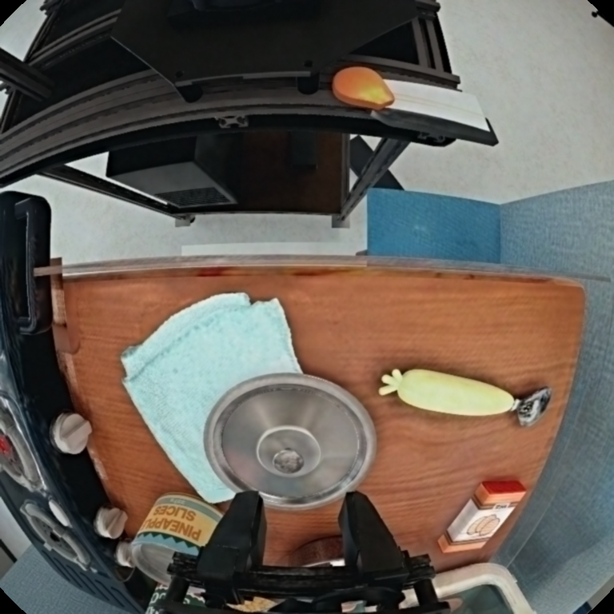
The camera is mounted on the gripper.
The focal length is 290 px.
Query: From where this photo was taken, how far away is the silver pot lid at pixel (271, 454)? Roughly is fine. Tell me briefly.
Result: The camera is 0.15 meters from the silver pot lid at pixel (271, 454).
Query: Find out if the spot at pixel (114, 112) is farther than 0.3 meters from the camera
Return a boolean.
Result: False
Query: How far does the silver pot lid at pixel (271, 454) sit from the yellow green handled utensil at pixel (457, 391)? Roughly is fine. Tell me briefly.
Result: Around 0.11 meters.
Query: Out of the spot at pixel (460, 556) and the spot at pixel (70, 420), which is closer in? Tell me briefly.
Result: I'd say the spot at pixel (70, 420).
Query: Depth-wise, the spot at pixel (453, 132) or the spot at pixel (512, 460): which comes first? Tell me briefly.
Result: I'd say the spot at pixel (453, 132).
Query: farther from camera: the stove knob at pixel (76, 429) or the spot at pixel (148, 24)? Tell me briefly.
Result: The stove knob at pixel (76, 429), by depth.
